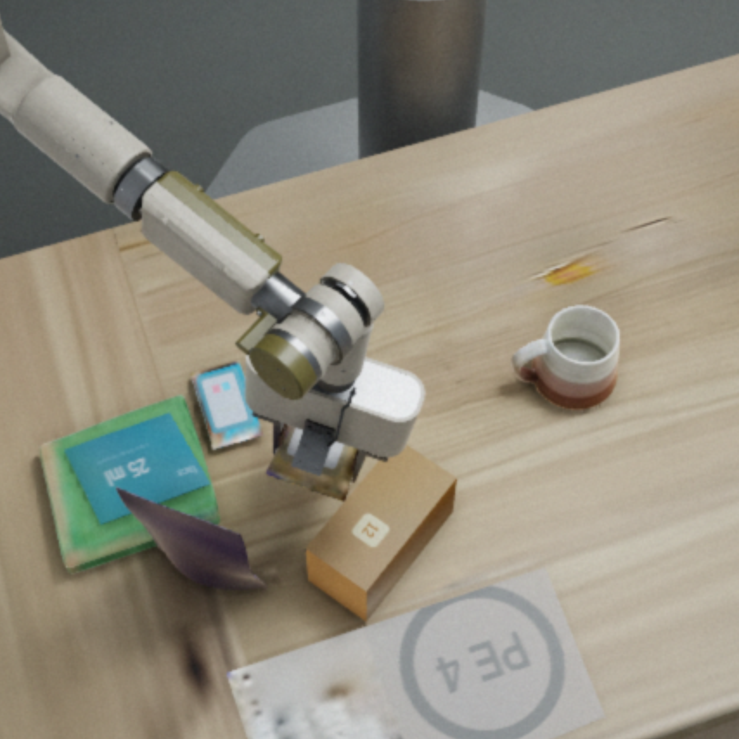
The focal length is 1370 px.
viewer distance to the flat light-grey rectangle @ [475, 712] ... 4.3 feet
the point at [501, 618] depth from viewpoint ... 4.5 feet
true distance the brown box @ [366, 546] to the small blue packet @ [224, 409] ... 0.8 feet
Euclidean the flat light-grey rectangle @ [475, 712]–the purple bag @ [168, 528] ... 1.1 feet
depth diff the small blue packet @ [224, 409] - the point at [284, 284] ... 1.5 feet
the brown box @ [366, 546] vs the point at [281, 312] nearer camera ... the point at [281, 312]
the point at [424, 726] / the point at [353, 677] distance ... 0.3 feet
depth at the point at [353, 677] ... 4.4 feet
